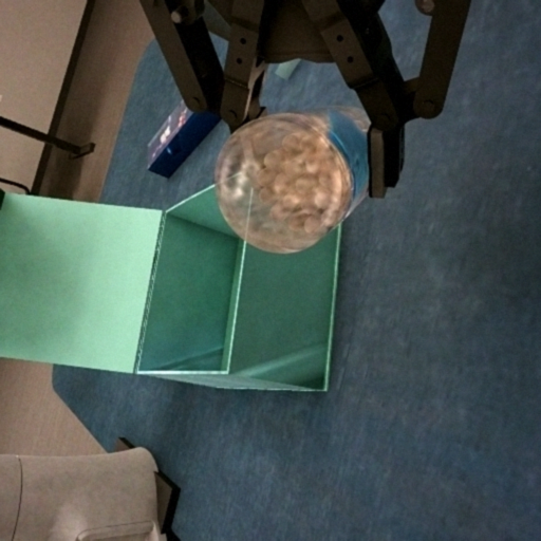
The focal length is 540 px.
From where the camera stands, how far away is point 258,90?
261 millimetres

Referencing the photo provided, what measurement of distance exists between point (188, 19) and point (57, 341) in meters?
0.366

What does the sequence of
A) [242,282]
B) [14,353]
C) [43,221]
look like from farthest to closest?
1. [43,221]
2. [14,353]
3. [242,282]

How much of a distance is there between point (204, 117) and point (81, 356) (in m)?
0.357

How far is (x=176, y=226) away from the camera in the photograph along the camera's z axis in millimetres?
546

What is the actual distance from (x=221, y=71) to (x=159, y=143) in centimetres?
53.2

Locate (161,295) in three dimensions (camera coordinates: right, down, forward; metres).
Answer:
(-0.107, 0.024, 0.525)

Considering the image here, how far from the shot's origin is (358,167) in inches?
9.01

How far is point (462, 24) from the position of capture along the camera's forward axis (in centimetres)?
19.2

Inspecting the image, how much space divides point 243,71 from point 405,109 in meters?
0.071

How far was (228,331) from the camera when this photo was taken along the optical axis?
558 millimetres

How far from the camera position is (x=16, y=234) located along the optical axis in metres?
0.536

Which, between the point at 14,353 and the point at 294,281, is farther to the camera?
the point at 14,353

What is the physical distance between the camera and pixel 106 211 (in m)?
0.544

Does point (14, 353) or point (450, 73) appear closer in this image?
point (450, 73)

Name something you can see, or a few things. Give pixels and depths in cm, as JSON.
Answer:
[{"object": "dark blue box", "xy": [165, 153], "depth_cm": 75.6}]

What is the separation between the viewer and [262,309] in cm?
40.3

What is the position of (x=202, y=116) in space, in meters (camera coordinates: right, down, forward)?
(-0.089, -0.202, 0.703)
